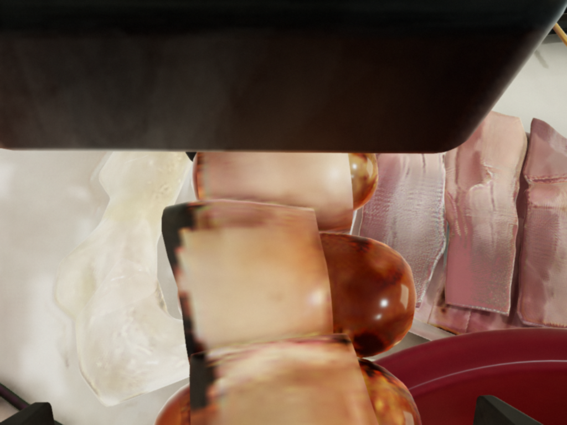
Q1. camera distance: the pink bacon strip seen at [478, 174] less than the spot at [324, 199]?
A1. nope

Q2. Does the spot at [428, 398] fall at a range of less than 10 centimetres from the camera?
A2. nope

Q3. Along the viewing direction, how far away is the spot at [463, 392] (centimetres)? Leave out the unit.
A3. 19.5

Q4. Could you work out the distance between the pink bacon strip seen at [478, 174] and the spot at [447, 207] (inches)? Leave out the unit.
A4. 1.3

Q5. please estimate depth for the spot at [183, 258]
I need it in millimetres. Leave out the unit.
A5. 124

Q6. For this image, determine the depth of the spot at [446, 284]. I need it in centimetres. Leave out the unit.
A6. 29.4

